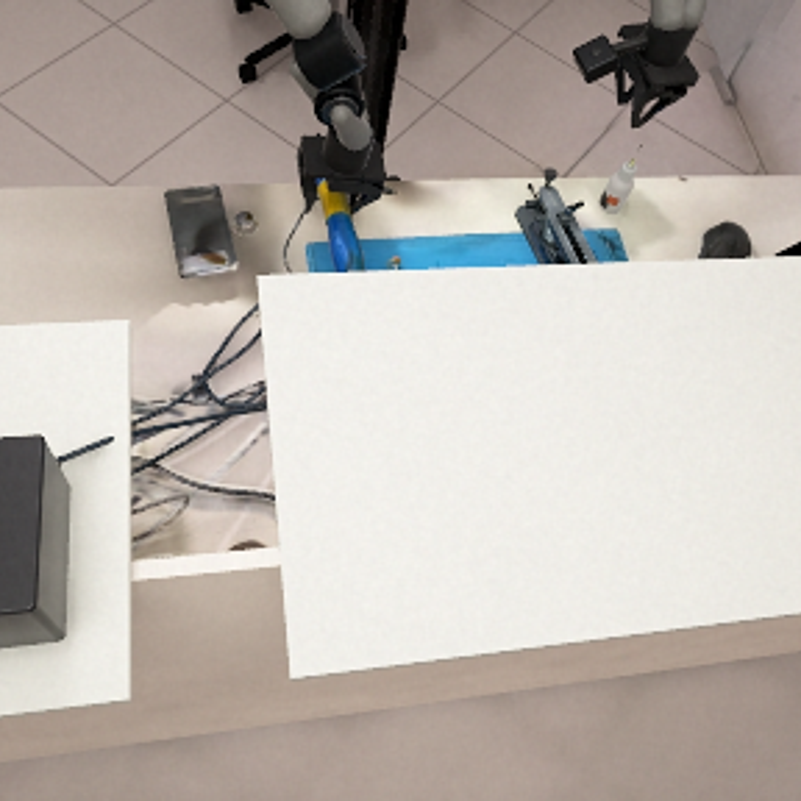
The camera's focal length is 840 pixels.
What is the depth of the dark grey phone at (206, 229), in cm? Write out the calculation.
Real size ≈ 7.2 cm
Edge pixels: (172, 236), (227, 225)
Size in pixels = √((227 − 172)² + (236 − 225)²) = 56 px
Depth = focal length × real size / size in pixels = 840 × 7.2 / 56 = 108.0 cm
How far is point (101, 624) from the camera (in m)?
0.646
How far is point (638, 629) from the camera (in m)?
0.705
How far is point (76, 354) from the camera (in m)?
0.749
